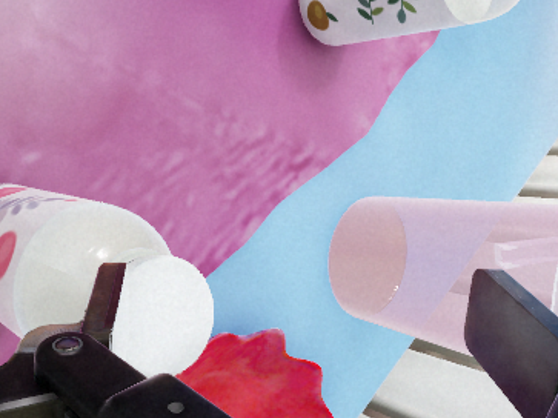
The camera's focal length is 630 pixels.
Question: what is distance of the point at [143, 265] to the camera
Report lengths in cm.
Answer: About 19.7 centimetres

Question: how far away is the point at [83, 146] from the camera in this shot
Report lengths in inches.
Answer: About 14.2 inches

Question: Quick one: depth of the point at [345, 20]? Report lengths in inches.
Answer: About 17.8 inches

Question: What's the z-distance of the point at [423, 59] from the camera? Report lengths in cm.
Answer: About 59.7 centimetres

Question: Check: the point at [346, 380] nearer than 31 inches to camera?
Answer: Yes

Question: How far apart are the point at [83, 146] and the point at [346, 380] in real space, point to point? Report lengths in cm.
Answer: About 31.4 centimetres

